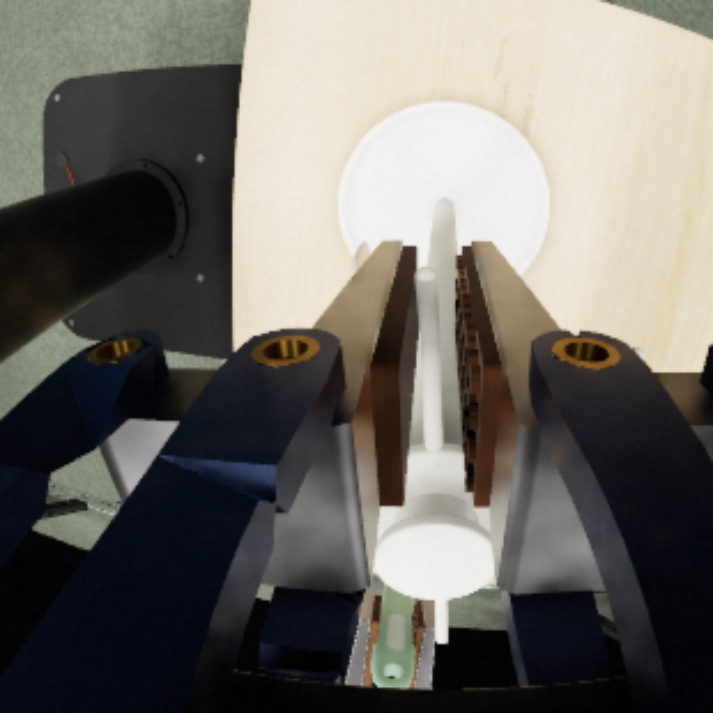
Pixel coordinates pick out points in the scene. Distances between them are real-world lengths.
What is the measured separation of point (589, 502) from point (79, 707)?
0.028m

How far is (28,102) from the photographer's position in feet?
3.413

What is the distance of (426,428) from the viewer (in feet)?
0.323

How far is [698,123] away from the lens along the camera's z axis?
38.1cm

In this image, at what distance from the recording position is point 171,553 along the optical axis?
0.074 ft

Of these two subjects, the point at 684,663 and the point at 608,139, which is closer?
the point at 684,663

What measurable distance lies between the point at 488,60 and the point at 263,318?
0.363m

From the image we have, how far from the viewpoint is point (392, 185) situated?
0.461 metres

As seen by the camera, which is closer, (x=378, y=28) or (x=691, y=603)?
(x=691, y=603)

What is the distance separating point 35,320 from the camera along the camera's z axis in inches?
18.03

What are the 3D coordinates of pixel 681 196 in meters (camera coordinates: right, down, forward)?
(0.335, -0.171, 0.420)

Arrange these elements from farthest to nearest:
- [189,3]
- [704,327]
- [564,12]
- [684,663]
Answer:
[189,3] > [704,327] > [564,12] > [684,663]

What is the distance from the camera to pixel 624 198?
17.11 inches

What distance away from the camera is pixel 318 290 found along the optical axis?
532 millimetres

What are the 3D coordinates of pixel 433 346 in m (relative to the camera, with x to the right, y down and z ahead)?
(0.015, -0.002, 0.093)

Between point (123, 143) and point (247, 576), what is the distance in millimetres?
856

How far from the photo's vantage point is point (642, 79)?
376mm

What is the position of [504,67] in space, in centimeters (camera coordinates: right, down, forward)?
(13.3, -27.6, 40.0)

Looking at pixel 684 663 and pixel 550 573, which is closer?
pixel 684 663

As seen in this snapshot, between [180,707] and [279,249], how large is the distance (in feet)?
1.719

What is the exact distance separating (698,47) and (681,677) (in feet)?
1.866

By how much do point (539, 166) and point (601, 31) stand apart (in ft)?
0.522

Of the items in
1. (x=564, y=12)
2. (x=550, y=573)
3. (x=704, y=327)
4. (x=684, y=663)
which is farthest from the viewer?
(x=704, y=327)
